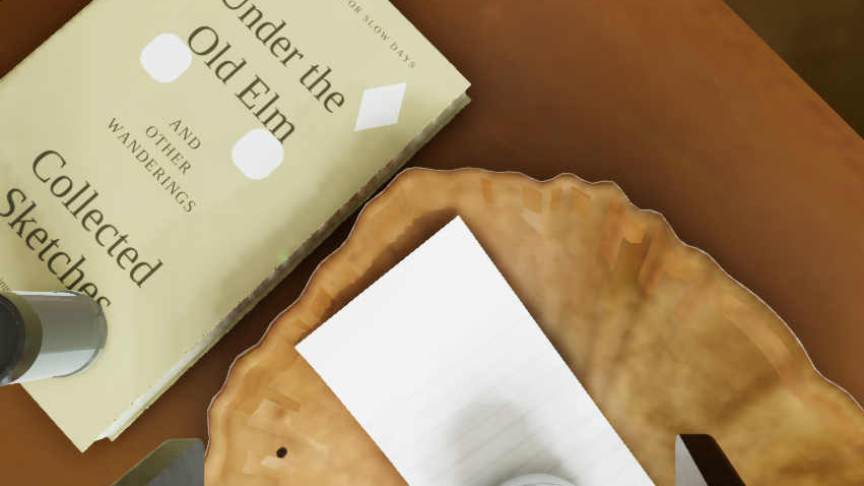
Which way, up or down in its own camera frame, should the end effector shift to point directly at the pale yellow book seen at (x=208, y=98)? Up.
What lateral offset separates the surface at (x=677, y=261) from the gripper's fingertips? Right: 7.5 centimetres.
What is the two-direction offset between the gripper axis and the surface at (x=814, y=176)? Right: 14.6 centimetres, up: 4.7 centimetres.
